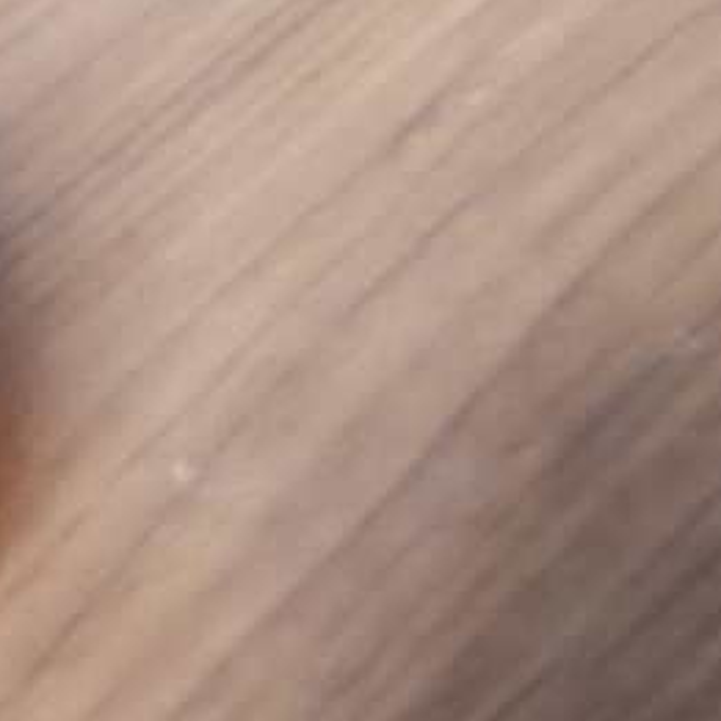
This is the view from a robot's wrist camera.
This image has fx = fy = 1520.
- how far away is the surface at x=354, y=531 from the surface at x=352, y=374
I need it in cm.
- 2.2 cm
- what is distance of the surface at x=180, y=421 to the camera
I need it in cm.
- 19.1 cm
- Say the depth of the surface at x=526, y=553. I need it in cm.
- 17.3 cm
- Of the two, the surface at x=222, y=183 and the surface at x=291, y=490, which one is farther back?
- the surface at x=222, y=183
